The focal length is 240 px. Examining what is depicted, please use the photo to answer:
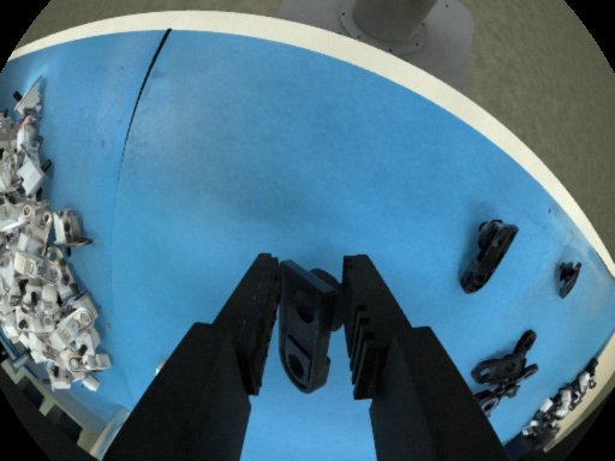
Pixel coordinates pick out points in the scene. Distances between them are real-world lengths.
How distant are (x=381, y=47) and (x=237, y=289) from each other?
658mm

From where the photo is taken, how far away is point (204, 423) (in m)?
0.020

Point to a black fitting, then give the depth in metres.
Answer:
(484, 268), 0.098 metres

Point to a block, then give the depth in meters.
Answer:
[69, 223], 0.098 meters

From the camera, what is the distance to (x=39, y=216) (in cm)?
9.9

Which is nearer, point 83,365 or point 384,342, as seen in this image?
point 384,342

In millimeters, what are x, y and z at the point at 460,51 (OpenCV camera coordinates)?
(443, -519, 445)

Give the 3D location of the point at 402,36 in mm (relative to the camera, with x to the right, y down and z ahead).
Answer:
(234, -476, 413)

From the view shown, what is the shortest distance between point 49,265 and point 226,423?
0.633ft

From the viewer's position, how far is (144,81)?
0.089 meters

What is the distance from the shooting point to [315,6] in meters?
0.437

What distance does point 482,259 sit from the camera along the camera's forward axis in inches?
3.63

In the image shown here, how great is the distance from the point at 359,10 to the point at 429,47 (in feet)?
0.733

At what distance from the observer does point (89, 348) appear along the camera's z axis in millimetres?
111

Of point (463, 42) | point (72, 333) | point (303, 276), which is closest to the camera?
point (303, 276)

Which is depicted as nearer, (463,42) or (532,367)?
(532,367)

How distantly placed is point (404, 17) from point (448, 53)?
0.754 feet

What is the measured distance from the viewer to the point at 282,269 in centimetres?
6.4

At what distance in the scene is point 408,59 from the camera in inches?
18.45

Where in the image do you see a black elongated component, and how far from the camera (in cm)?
(302,288), 6.1 cm
